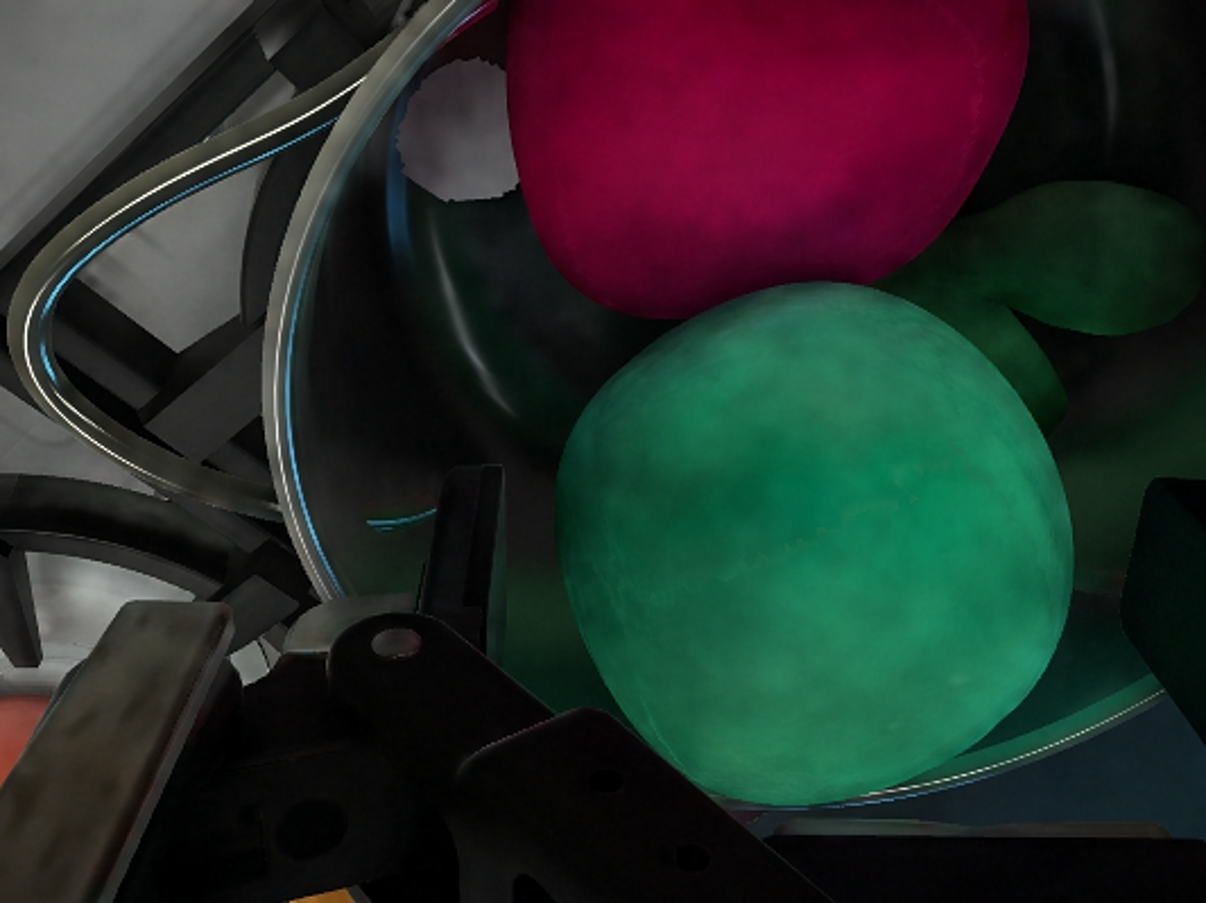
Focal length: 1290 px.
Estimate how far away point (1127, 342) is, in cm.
19.5
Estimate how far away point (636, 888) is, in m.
0.080
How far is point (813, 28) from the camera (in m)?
0.128
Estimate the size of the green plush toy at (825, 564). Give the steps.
Physical size: about 5.9 cm
Opposite edges: (699, 312), (928, 769)
Size in the image = sqrt((928 - 699)^2 + (769 - 312)^2) = 511 px
